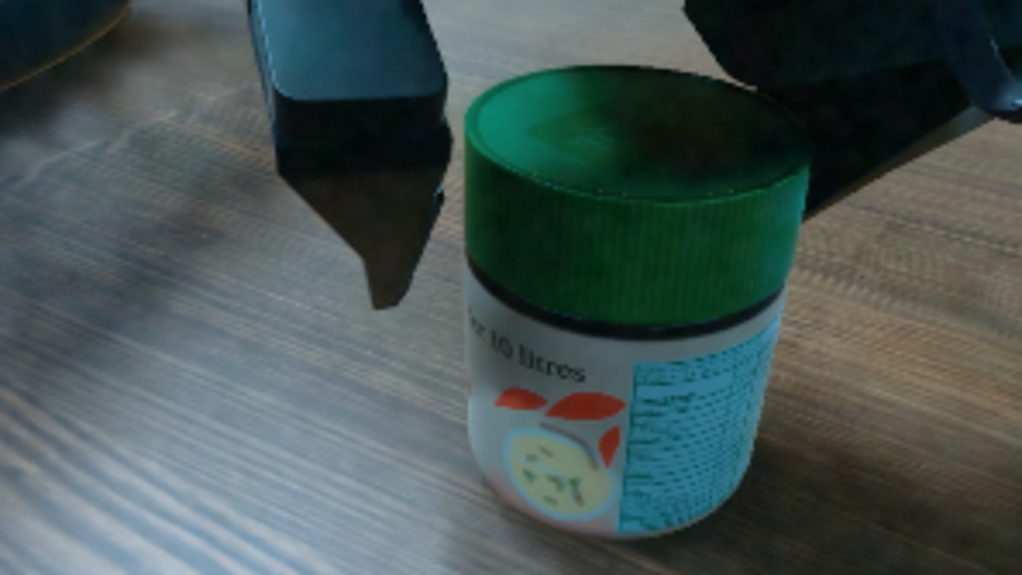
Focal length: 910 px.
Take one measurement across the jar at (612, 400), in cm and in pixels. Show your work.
Actual size ≈ 6.1 cm
Edge pixels: (468, 387), (760, 415)
Size in the image = √((760 - 468)² + (415 - 387)²) = 293 px
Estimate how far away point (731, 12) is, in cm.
12.2
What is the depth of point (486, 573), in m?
0.185
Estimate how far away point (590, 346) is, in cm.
16.3
